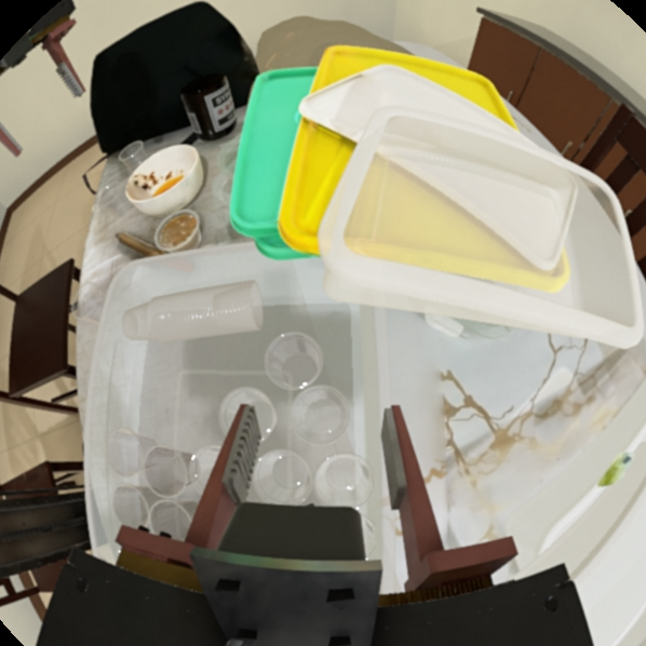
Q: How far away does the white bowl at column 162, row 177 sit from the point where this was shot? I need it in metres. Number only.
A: 0.349
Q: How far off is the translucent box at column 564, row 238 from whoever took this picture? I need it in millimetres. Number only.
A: 173
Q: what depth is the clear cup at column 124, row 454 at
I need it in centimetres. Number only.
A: 22.2
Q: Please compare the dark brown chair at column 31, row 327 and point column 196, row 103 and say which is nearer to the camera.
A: point column 196, row 103
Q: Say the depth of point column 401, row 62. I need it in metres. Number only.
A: 0.295
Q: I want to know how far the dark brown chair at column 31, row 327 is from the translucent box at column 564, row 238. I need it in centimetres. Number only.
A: 134.1
